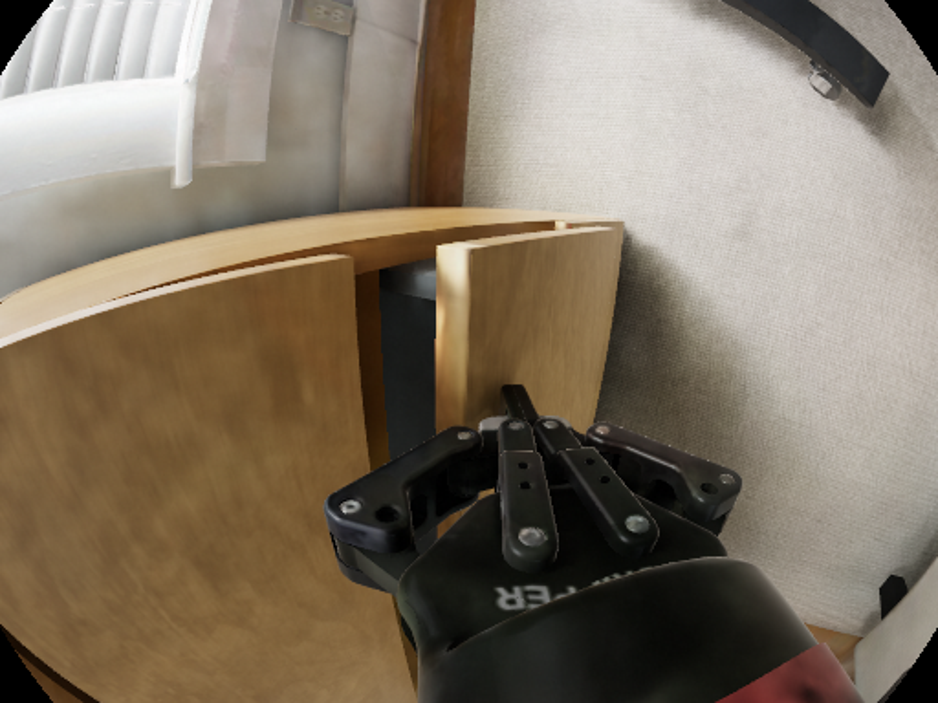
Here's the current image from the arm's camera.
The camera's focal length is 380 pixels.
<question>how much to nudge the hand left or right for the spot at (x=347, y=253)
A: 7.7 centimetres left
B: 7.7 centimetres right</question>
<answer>A: 7.7 centimetres left</answer>
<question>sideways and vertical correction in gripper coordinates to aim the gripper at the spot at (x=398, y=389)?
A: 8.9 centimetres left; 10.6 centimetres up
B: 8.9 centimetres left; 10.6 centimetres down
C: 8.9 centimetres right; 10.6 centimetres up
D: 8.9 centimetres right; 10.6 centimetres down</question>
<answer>B: 8.9 centimetres left; 10.6 centimetres down</answer>
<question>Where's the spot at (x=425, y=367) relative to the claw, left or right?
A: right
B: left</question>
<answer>B: left</answer>
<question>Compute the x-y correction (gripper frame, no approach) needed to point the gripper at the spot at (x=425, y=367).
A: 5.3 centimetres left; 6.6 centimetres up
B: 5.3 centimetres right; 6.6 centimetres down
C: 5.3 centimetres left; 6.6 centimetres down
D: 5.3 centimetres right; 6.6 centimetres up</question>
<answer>C: 5.3 centimetres left; 6.6 centimetres down</answer>
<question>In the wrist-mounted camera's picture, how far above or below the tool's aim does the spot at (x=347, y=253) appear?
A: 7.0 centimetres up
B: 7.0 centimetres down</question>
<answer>A: 7.0 centimetres up</answer>
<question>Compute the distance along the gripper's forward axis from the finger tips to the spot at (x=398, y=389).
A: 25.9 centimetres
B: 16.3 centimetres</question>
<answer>A: 25.9 centimetres</answer>
